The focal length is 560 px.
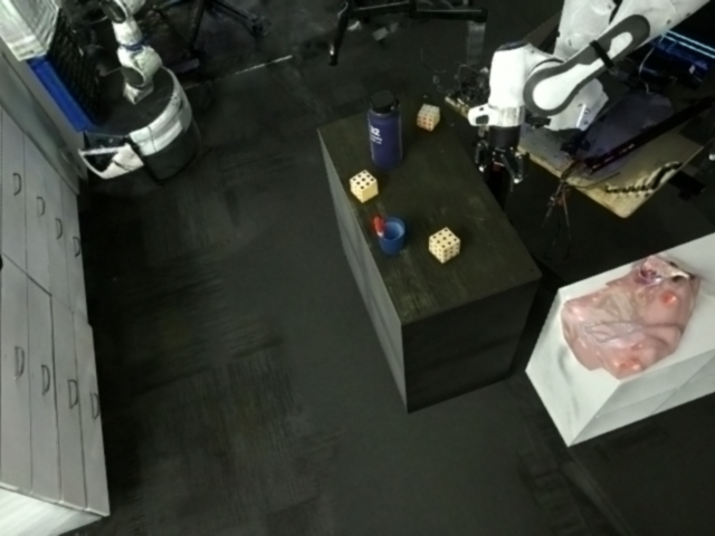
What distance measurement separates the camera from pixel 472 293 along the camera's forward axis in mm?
1460

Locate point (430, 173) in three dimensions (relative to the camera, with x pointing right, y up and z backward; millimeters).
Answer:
(218, 281, -1682)

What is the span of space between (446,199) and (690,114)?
29.80 inches

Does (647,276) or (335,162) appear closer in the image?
(647,276)

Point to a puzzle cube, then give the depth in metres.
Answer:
(449, 241), 1.478 metres

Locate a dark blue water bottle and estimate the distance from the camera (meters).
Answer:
[384,131], 1.574 meters

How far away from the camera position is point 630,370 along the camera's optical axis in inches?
56.52

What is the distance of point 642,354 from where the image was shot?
1.441m

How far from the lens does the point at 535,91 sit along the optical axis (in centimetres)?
119.8

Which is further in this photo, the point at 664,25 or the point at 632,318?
the point at 632,318

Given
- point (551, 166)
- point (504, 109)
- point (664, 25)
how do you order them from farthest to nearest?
point (551, 166)
point (504, 109)
point (664, 25)

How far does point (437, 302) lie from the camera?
145.6 centimetres

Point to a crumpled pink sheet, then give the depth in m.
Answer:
(640,331), 1.497 m

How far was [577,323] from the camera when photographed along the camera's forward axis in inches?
60.59

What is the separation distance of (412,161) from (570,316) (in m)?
0.633

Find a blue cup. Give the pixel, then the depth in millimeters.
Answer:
(397, 229), 1536 millimeters

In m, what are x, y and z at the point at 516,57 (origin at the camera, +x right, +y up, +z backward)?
(0.351, 0.464, -1.255)

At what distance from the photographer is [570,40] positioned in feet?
4.493

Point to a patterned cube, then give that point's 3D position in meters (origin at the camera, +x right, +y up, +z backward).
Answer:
(362,183), at (0.015, 0.242, -1.613)

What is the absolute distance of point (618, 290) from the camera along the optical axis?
1.570 m

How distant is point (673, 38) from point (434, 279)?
1091 mm

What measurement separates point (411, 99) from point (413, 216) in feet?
1.554
